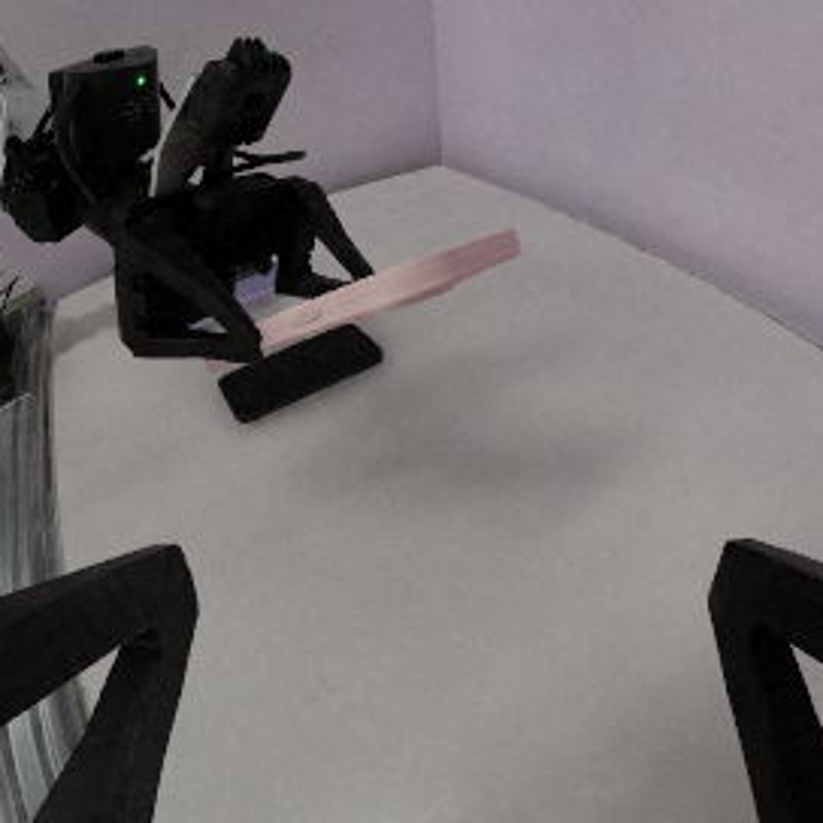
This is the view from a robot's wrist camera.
Does the black phone @ (301, 370) lie left or right of the jaws?
left
How far must I push the gripper forward so the fingertips line up with the black phone @ (301, 370)? (Unit: inches) Round it. Just the number.
15
For alignment with the surface at (40, 98), what lateral step should the arm take? (Unit: inches) Round it. Just the number. Use signs: + is right.
-12
